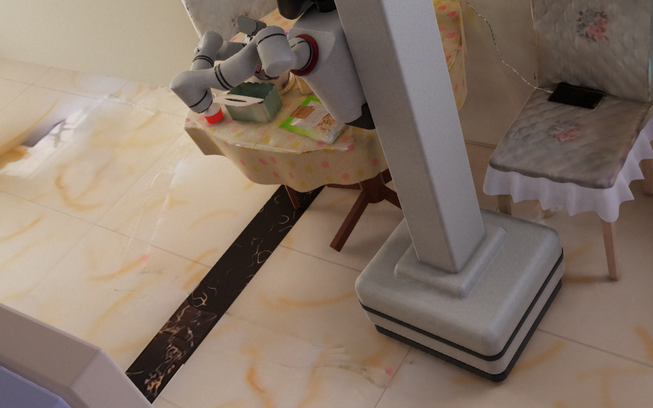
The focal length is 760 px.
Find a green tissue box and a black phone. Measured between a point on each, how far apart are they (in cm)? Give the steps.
Green tissue box: at (256, 103), depth ≈ 251.9 cm
Black phone: at (574, 97), depth ≈ 261.8 cm
Offset in the image plane ≈ 108.5 cm
Depth offset = 261.8 − 251.9 = 9.9 cm
Straight-line distance = √(offset in the image plane² + depth offset²) = √(108.5² + 9.9²) = 109.0 cm
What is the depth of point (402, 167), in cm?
218.7
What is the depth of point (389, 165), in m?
2.219
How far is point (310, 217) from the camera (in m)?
3.334
